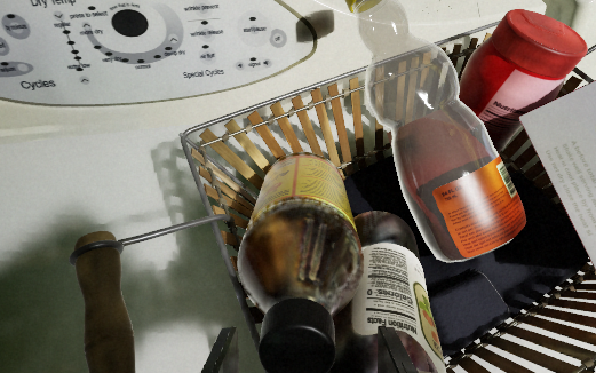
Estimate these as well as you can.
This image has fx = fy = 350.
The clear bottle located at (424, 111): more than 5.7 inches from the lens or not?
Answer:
Yes
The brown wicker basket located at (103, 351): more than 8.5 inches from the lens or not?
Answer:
No
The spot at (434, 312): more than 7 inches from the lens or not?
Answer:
Yes
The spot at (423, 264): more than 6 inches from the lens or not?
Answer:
Yes
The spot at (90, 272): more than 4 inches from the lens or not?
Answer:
Yes
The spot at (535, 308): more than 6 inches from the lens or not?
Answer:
Yes
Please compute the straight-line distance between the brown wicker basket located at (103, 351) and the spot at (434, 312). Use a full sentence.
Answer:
The distance separating the brown wicker basket located at (103, 351) and the spot at (434, 312) is roughly 8.2 inches.
